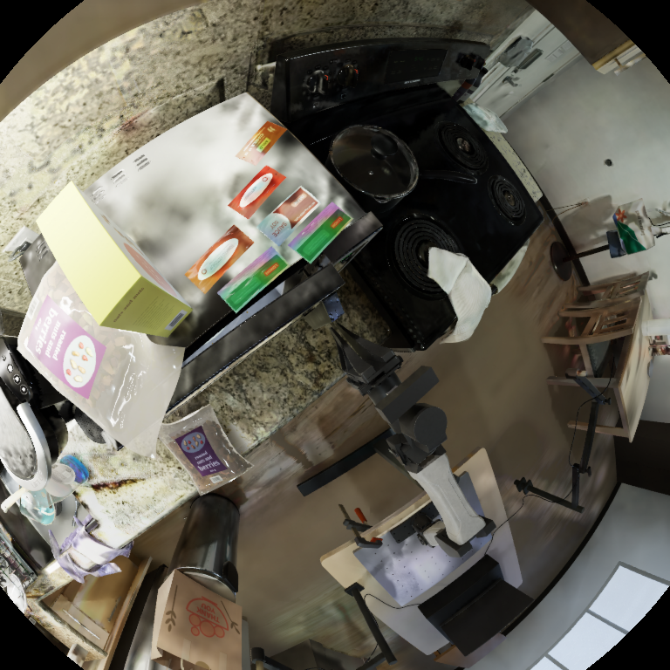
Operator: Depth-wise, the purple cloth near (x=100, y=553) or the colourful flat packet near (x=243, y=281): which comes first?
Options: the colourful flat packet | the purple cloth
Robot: the colourful flat packet
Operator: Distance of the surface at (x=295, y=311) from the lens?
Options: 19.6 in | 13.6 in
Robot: 13.6 in
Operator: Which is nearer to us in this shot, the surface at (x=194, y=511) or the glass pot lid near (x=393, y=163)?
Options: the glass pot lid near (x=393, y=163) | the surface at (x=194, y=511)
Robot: the glass pot lid near (x=393, y=163)
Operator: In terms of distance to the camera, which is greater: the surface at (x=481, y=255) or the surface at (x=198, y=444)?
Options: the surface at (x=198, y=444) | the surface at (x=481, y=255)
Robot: the surface at (x=481, y=255)
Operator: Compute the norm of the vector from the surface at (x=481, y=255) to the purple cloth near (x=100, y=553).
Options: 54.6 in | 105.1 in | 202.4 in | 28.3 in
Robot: 54.6 in
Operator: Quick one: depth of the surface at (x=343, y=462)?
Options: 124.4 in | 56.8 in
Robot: 56.8 in
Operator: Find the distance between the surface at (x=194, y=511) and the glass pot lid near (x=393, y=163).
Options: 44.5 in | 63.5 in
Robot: 63.5 in
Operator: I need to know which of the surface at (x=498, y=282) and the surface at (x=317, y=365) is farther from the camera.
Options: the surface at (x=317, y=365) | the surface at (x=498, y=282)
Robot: the surface at (x=498, y=282)
